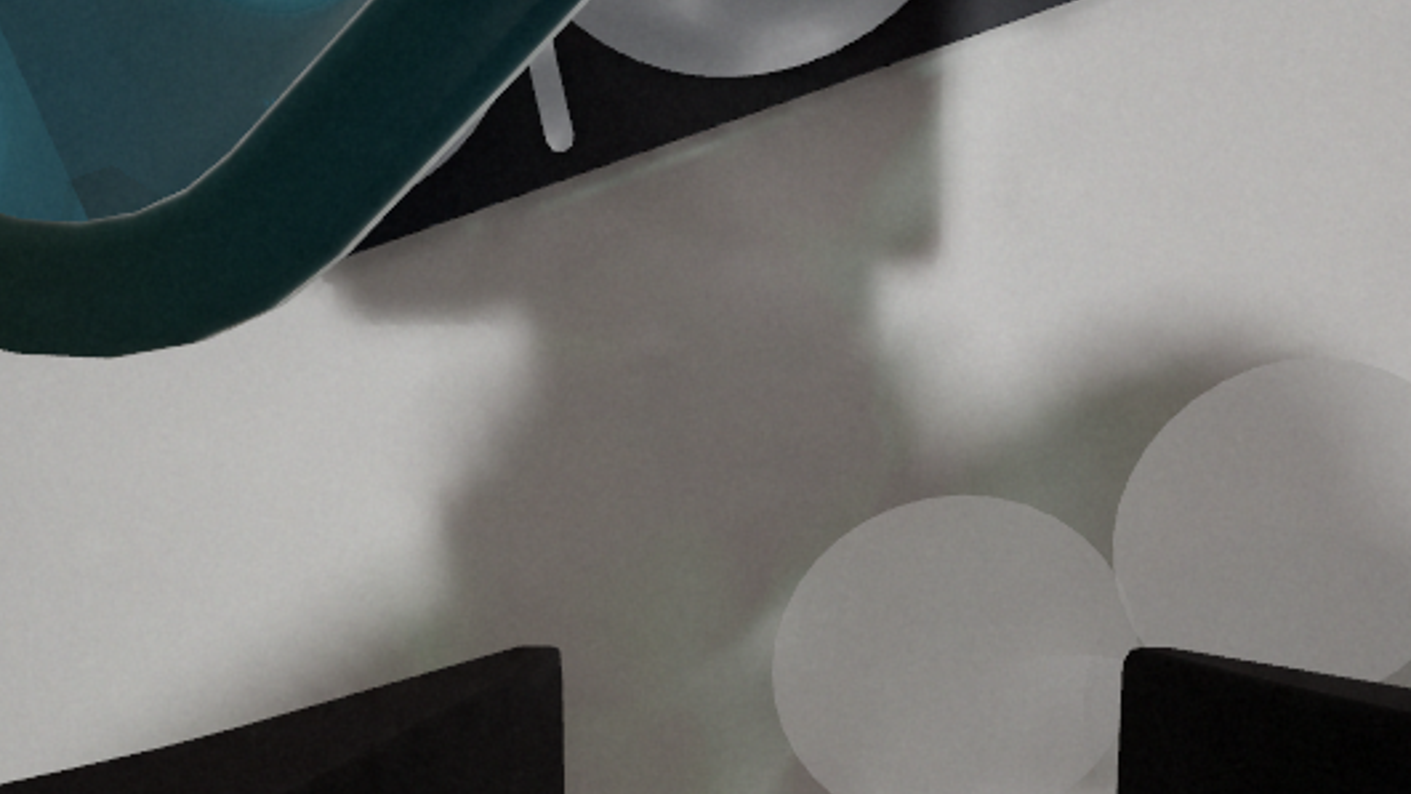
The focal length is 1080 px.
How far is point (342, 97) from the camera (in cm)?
8.0
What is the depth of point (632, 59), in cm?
16.3
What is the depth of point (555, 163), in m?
0.166
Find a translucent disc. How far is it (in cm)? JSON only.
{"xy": [853, 654], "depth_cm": 18.2}
